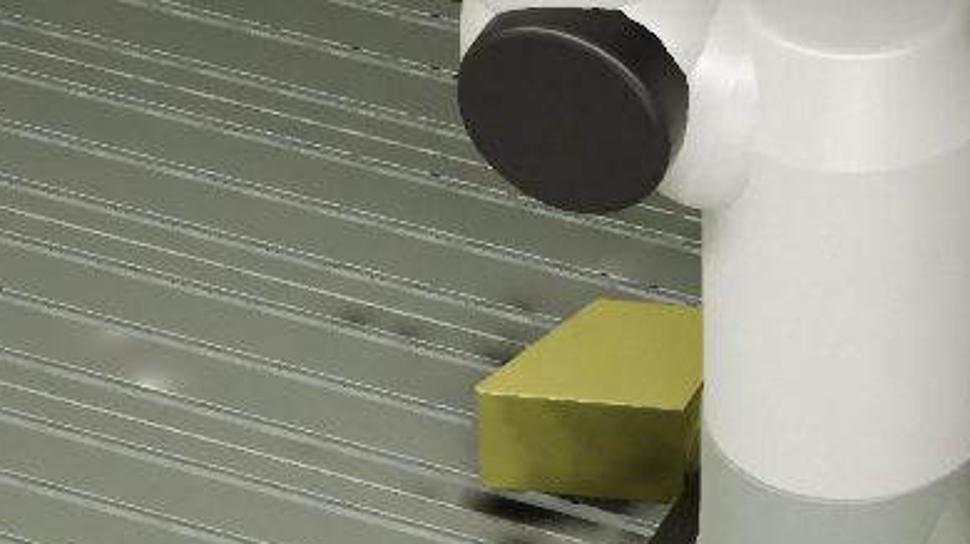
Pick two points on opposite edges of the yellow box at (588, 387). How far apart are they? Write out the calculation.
Actual span ~ 9.4 cm
Edges: (585, 496), (592, 300)
Apparent span = sqrt((592 - 585)**2 + (496 - 300)**2) = 196 px
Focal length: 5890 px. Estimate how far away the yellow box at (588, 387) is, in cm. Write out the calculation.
Depth = focal length * actual span / apparent span = 5890 * 9.4 / 196 = 282.5 cm
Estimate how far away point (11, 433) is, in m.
2.831
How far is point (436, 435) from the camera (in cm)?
281.9
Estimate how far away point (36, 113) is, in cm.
301.6
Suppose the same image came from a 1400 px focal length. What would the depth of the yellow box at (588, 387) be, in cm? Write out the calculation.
Depth = focal length * actual span / apparent span = 1400 * 9.4 / 196 = 67.1 cm
